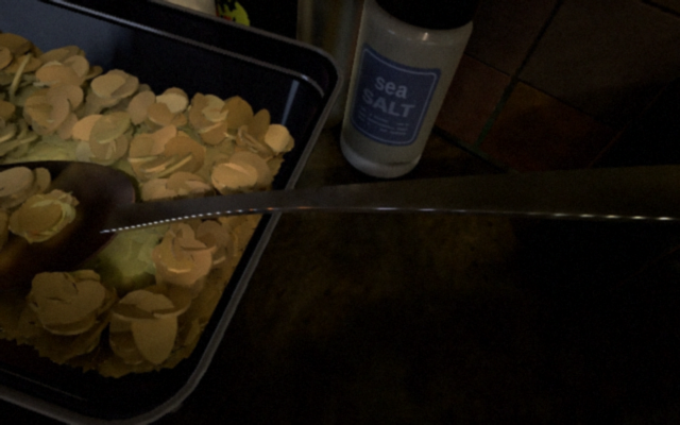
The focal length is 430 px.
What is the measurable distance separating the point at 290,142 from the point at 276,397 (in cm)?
9.8

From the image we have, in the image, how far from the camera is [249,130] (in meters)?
0.17

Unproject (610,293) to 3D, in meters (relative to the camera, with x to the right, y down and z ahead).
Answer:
(0.124, 0.037, 0.198)

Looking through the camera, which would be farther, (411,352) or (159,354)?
(411,352)

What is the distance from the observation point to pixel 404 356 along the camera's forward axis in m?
0.17

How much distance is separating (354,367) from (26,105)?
0.517 feet

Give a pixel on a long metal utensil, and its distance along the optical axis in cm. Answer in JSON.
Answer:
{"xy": [618, 186], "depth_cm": 10.1}

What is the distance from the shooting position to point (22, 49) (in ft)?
0.58

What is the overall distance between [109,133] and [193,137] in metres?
0.03

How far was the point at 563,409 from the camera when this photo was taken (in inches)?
6.51

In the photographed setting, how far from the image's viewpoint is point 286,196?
118 mm

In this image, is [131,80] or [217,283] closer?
[217,283]

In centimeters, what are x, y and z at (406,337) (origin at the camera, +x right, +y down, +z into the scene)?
(2.7, 5.0, 17.4)

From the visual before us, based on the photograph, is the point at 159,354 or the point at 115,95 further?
the point at 115,95

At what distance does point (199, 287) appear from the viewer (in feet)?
0.44

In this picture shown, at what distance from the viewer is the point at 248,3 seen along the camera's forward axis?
0.665 feet

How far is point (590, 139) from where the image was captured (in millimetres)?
196

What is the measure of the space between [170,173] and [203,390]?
0.257ft
